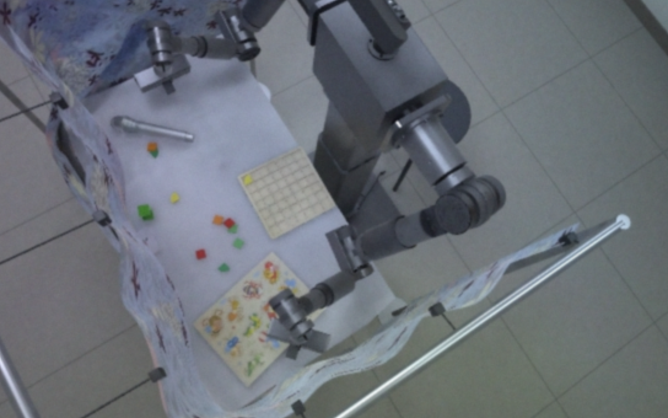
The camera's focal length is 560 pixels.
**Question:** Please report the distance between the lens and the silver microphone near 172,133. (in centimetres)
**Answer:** 169

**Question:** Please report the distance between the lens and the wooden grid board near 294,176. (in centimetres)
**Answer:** 173

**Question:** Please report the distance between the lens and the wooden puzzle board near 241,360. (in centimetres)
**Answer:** 157

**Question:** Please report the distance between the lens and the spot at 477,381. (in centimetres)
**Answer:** 235

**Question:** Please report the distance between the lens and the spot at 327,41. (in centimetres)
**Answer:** 128

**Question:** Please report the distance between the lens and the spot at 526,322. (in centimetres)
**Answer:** 244

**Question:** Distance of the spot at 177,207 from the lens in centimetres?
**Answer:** 168

